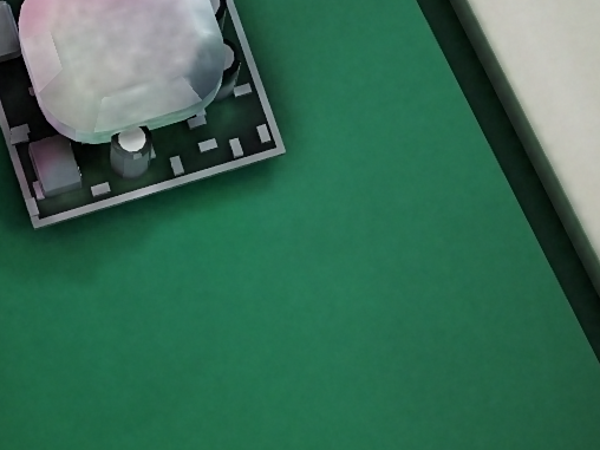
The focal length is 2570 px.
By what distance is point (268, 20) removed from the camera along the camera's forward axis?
39.5cm

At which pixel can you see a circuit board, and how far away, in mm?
[126, 103], 367 mm

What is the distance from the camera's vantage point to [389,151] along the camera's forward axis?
0.39m

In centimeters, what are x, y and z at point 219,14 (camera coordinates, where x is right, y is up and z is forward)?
(-1.2, 3.1, 37.7)

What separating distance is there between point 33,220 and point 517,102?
0.08 metres

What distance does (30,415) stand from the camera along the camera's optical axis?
377 mm

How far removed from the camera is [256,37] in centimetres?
39.4

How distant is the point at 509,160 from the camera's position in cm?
39.8

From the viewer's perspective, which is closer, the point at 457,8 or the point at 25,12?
the point at 25,12

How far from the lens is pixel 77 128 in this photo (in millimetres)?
368

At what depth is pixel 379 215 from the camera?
0.39 meters

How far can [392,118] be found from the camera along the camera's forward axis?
393mm

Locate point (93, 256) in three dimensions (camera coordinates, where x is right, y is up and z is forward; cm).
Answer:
(-3.1, -0.5, 38.4)

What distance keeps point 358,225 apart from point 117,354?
42mm

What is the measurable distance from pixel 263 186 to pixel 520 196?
0.132 ft

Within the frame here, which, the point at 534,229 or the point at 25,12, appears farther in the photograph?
the point at 534,229

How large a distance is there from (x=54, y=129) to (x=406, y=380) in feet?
0.21
